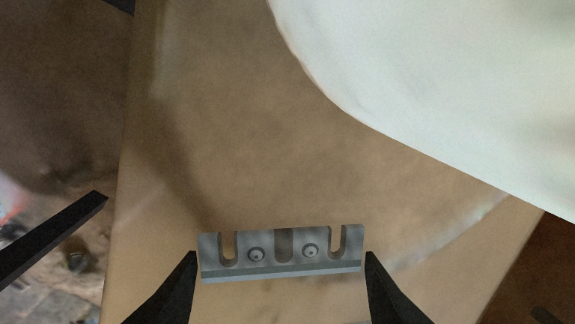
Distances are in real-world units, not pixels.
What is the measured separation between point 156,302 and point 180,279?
1.4 cm

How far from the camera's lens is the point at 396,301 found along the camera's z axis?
10.0 centimetres

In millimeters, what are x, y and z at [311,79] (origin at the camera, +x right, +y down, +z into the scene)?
(10, -35, 111)

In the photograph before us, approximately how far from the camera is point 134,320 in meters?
0.093

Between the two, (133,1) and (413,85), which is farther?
(133,1)

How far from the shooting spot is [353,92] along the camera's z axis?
7.0 centimetres

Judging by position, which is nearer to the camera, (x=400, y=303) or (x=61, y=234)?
(x=400, y=303)

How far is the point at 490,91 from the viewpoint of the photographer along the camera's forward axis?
0.025m

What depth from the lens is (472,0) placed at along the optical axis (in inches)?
0.79

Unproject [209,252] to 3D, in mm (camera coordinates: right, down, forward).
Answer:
(-39, 45, 128)

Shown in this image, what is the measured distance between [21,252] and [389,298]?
0.789 meters

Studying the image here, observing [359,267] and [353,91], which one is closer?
[353,91]

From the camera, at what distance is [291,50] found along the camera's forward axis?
0.102m

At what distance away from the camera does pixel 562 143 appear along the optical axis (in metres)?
0.023

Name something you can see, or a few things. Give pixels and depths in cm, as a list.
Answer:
- grey slotted metal blade (276, 253): 13.3 cm

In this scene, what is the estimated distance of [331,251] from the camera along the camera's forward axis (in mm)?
141

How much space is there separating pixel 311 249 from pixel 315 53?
9.6 cm

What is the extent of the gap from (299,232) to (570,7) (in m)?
0.124
